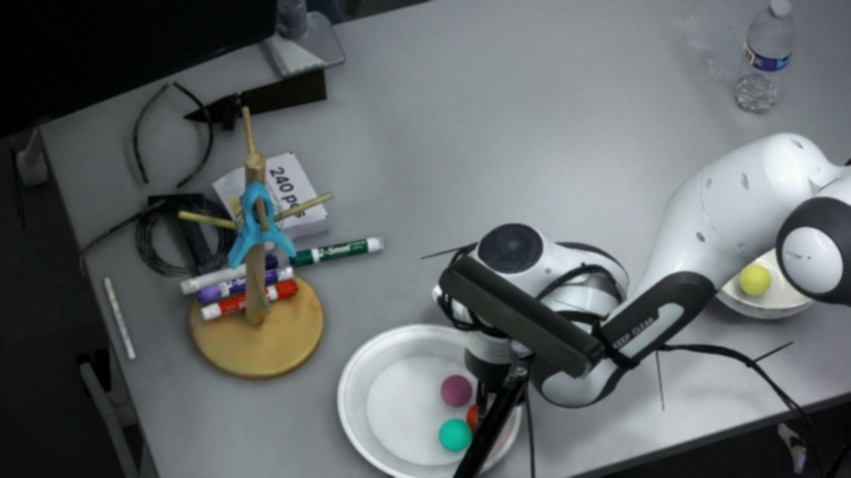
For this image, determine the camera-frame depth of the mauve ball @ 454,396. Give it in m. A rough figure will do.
2.9 meters
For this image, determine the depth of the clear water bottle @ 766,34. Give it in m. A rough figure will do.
3.1 meters
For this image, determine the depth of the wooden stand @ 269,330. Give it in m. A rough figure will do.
2.9 meters
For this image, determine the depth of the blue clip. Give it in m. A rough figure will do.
2.7 meters
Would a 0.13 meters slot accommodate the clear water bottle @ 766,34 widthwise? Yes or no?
Yes
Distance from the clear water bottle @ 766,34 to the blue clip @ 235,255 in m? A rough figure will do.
0.8 meters
